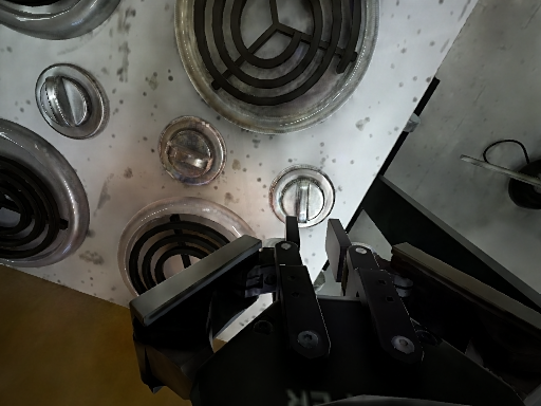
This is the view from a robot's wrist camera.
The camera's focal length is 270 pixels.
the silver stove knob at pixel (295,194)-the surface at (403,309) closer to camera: surface at (403,309)
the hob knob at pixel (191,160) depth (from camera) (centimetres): 19.8
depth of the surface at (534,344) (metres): 0.080
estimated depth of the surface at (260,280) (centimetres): 12.3
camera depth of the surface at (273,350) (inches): 3.0
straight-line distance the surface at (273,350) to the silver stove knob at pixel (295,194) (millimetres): 148
